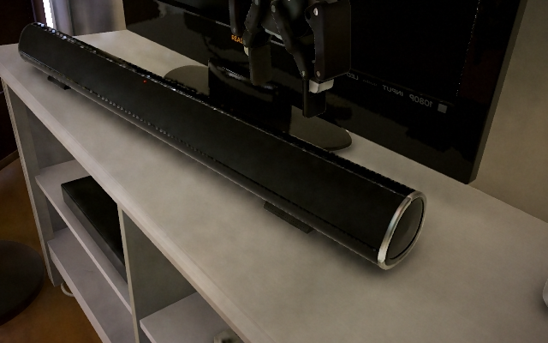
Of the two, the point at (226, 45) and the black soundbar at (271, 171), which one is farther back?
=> The point at (226, 45)
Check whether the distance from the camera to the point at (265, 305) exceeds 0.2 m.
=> Yes
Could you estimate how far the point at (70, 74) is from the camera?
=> Roughly 0.771 m
